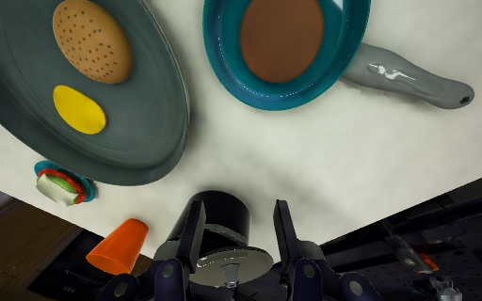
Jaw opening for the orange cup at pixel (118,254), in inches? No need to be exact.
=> Something like 3 in.
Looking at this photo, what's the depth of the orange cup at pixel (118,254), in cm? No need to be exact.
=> Its depth is about 28 cm.
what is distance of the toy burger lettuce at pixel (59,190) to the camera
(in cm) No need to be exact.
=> It's roughly 27 cm from the lens.
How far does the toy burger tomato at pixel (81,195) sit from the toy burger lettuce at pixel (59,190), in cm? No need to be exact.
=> Close to 3 cm.
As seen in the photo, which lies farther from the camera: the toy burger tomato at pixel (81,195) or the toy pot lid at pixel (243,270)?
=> It would be the toy burger tomato.
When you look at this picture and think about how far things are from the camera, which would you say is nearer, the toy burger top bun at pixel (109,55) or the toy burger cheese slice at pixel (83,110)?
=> It looks like the toy burger top bun is nearer.
